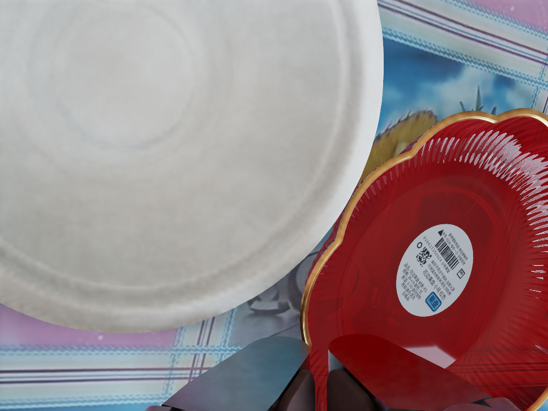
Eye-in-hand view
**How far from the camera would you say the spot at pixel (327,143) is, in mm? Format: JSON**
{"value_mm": 191}

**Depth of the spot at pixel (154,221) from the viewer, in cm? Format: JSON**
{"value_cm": 19.7}

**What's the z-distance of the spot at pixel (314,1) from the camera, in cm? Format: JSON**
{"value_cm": 18.1}

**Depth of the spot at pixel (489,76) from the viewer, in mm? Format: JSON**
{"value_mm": 264}

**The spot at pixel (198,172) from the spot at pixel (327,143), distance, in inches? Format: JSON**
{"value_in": 1.8}

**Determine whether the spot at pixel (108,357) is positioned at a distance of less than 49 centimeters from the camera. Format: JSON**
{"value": true}

